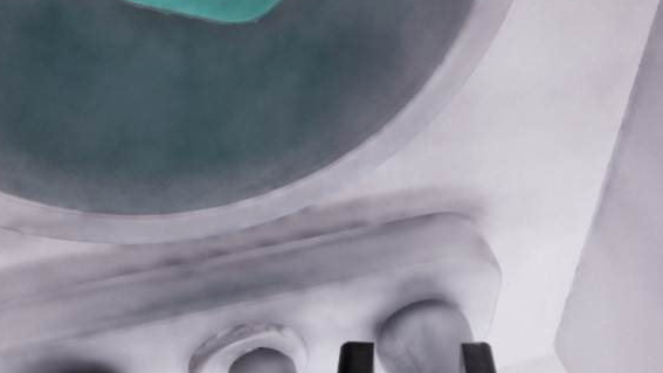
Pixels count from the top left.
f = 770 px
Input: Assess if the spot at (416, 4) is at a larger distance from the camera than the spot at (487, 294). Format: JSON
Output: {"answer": false}
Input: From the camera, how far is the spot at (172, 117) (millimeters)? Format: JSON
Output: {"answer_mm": 225}
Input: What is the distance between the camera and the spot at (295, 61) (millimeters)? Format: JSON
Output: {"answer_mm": 227}
